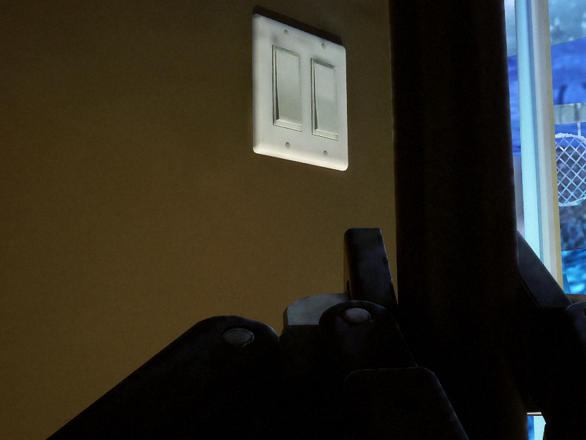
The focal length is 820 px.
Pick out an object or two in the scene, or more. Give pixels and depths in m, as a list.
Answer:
- double light switch (274, 130): 0.661 m

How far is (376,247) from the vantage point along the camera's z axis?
15.5cm

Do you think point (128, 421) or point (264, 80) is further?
point (264, 80)

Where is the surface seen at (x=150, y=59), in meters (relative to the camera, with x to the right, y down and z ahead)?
(-0.102, -0.115, 0.585)

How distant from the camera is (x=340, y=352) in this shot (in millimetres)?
114

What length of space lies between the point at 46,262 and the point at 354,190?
31.4 cm

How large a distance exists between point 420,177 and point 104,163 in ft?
1.44

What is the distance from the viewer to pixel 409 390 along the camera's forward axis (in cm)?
9.8

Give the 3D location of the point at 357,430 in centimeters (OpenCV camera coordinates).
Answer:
(0.8, 2.4, 9.5)

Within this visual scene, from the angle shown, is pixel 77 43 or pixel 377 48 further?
pixel 377 48

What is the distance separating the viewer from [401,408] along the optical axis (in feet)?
0.32

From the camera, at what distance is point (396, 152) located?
142 millimetres

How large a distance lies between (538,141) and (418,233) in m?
0.95

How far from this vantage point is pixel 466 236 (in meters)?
0.13

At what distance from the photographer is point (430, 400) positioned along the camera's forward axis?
0.10m

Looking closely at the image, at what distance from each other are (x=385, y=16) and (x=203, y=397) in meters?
0.73

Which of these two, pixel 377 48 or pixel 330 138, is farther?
pixel 377 48

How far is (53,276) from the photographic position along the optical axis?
0.51m
